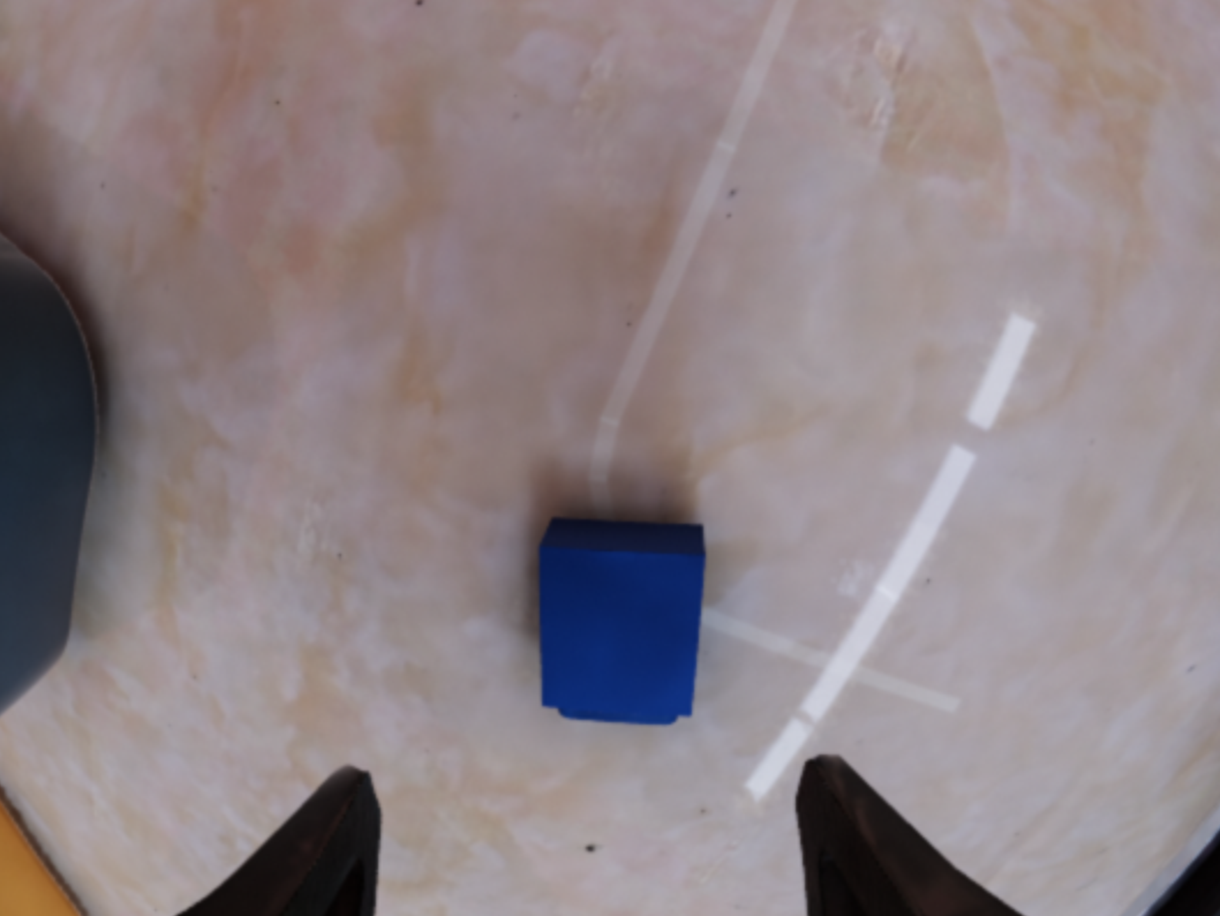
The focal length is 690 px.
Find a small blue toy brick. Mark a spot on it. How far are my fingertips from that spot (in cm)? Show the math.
Where the fingertips would meet: pixel (586, 805), depth ≈ 8.8 cm
Small blue toy brick: pixel (630, 577), depth ≈ 12.9 cm
Forward = object depth - fingertip depth = 12.9 - 8.8 = 4.1 cm
Right of the fingertips ≈ 0.8 cm
Down from the fingertips ≈ -2.4 cm
Distance = sqrt(forward^2 + right^2 + down^2) = sqrt(4.1^2 + 0.8^2 + (-2.4)^2) = 4.8 cm
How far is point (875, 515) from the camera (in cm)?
13.8
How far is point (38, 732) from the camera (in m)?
0.19
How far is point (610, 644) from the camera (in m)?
0.13
